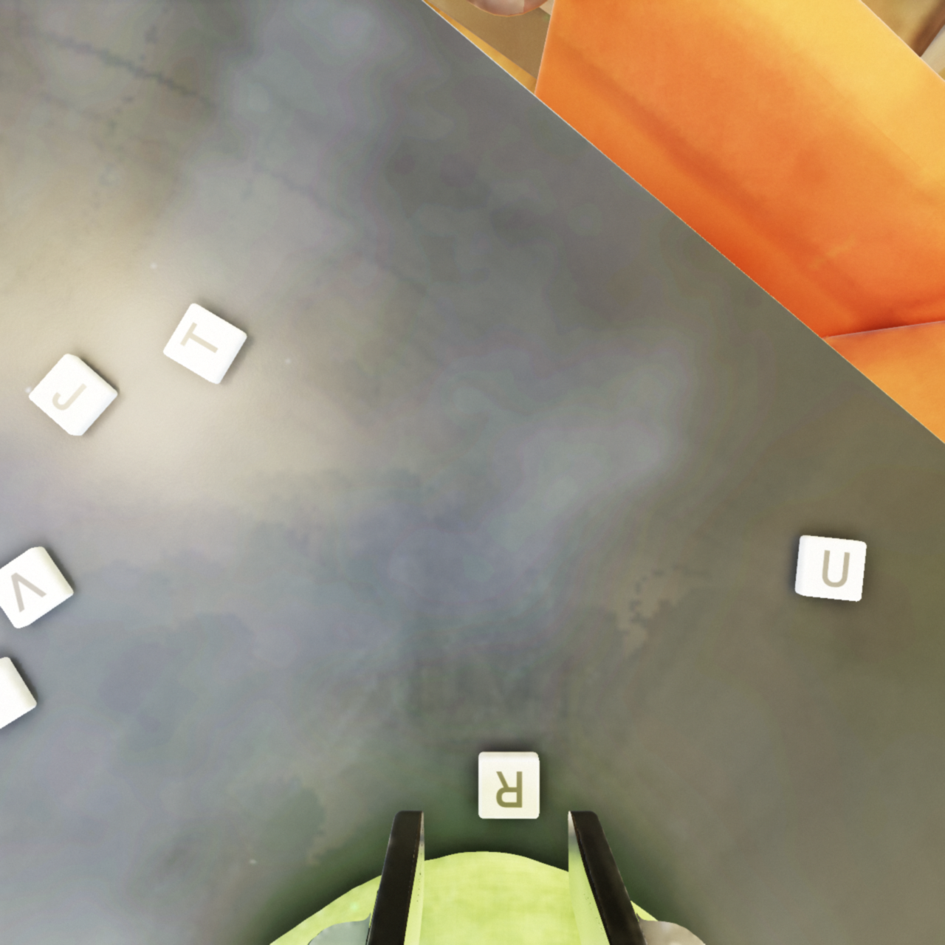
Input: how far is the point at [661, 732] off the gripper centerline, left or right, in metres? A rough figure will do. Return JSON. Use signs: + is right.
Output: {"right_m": 0.05}
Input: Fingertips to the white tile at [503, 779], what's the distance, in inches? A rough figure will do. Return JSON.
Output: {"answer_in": 1}
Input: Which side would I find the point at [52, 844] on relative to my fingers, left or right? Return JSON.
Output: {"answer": "left"}
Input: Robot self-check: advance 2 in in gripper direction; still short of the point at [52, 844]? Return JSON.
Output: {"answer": false}
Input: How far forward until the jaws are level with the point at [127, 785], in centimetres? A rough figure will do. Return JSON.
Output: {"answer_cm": 3}
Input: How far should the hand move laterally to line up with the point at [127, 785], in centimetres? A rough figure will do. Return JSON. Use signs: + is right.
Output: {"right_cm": -12}
